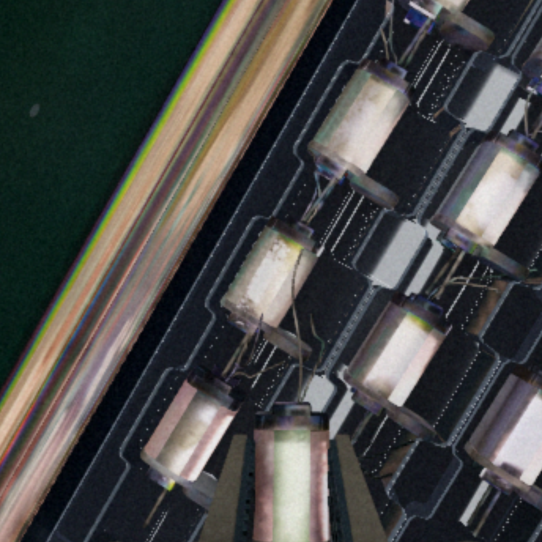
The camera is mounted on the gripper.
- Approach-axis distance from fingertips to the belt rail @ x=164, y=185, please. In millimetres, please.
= 90
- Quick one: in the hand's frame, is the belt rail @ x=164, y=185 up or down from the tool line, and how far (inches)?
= 3.3 up
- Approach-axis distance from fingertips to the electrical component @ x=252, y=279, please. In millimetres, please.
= 53
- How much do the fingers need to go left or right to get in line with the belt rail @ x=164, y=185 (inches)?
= 2.2 left
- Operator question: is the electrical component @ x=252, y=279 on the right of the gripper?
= No.
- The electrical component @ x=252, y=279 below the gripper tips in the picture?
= No.
